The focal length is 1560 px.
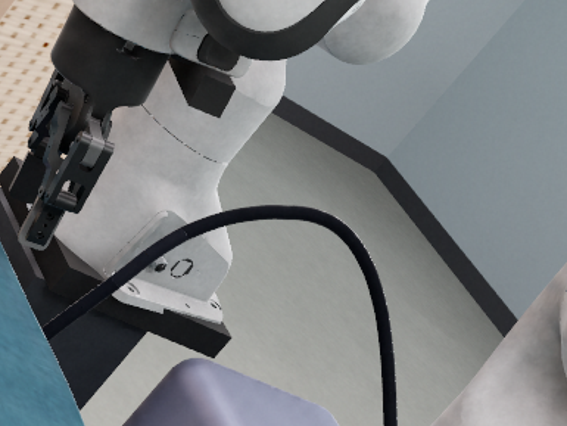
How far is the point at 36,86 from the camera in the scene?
2368 millimetres

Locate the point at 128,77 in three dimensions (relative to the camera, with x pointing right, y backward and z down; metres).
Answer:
(-0.105, -1.062, -0.092)

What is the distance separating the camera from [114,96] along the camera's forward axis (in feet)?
3.495

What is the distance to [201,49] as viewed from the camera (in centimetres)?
106.6

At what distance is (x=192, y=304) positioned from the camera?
4.748ft

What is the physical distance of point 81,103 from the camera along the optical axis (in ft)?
3.513

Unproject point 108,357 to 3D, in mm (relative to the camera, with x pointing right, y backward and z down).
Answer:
(-161, -1431, 133)

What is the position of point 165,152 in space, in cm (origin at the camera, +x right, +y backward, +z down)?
(-10.2, -134.4, -5.2)

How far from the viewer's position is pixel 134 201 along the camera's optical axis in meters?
1.351

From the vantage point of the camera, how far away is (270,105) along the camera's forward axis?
4.460 ft

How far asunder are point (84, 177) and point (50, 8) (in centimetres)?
122.8

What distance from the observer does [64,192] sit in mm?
1067

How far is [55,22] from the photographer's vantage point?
7.465 ft
